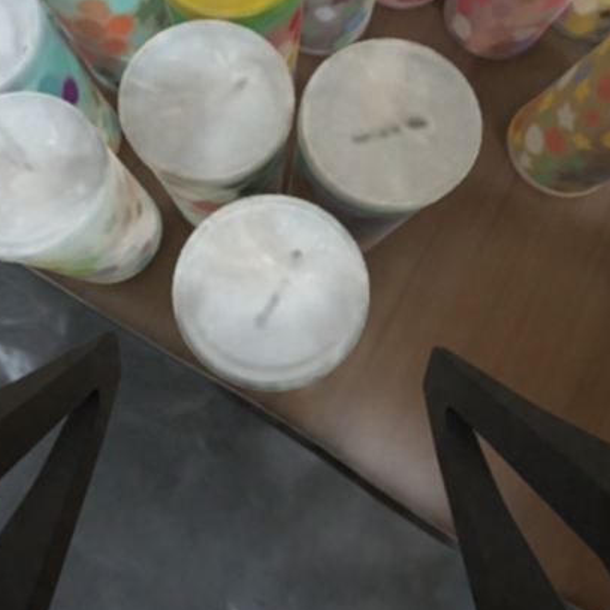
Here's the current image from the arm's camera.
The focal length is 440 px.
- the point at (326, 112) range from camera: 14.4 cm
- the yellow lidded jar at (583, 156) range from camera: 21.6 cm
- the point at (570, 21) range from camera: 25.6 cm
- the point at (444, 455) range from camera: 11.2 cm
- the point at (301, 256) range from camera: 14.0 cm
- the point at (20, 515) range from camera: 9.0 cm
